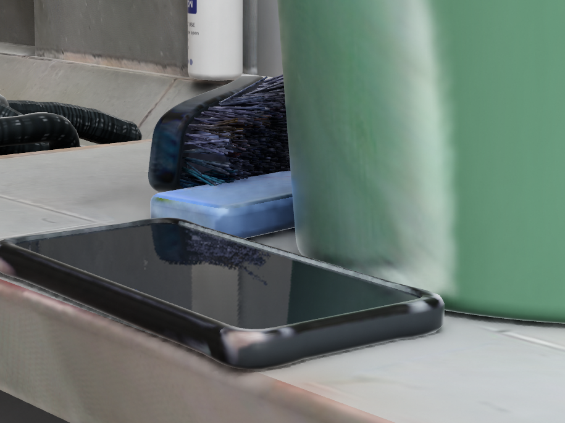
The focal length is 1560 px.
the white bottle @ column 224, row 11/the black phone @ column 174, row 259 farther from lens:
the white bottle
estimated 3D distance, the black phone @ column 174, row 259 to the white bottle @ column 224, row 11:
70.0 centimeters
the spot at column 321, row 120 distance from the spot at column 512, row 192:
8.7 centimeters
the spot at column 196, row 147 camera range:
74.0 centimeters
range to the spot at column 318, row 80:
58.3 centimeters
